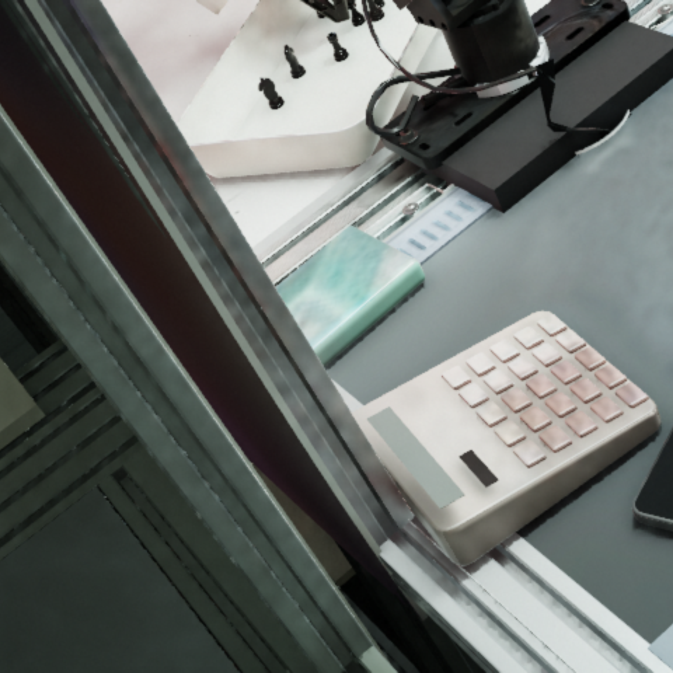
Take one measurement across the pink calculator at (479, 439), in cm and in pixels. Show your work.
Real size ≈ 13.9 cm
Endpoints: (402, 495), (599, 353)
Size in the image = √((599 − 402)² + (495 − 353)²) = 243 px
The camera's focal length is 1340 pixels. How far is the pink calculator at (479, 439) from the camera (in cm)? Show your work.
Distance = focal length × real size / size in the image = 1340 × 13.9 / 243 = 76.7 cm
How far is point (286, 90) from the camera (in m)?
1.120
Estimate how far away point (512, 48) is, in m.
0.942
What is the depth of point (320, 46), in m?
1.153
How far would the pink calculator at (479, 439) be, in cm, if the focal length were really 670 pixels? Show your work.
Distance = focal length × real size / size in the image = 670 × 13.9 / 243 = 38.3 cm
